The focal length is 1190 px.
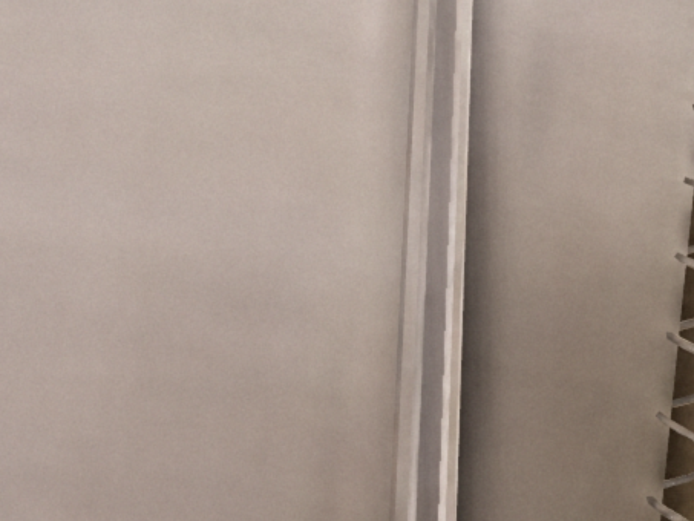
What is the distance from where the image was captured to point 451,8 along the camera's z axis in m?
0.131

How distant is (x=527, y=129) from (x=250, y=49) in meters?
0.032

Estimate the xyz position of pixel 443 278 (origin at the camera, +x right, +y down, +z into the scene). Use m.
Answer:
(0.010, 0.002, 0.123)

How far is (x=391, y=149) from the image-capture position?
128mm

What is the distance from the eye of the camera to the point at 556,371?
0.401 ft

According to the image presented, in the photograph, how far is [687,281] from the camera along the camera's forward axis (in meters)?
0.129

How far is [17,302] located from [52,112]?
0.071 feet

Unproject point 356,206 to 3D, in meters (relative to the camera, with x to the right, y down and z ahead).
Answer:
(0.001, -0.006, 0.127)

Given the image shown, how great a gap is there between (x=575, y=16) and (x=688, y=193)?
2.4cm

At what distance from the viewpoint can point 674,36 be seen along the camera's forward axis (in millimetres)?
129

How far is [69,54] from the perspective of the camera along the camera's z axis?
13.6 cm

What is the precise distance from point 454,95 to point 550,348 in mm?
28

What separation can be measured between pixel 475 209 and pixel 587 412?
0.082 feet

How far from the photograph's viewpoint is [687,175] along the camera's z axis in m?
0.125

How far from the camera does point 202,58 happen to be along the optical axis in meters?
0.134

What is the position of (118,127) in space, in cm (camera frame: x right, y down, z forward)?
(-2.5, -1.4, 13.2)

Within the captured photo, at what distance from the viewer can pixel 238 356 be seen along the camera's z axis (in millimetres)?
123
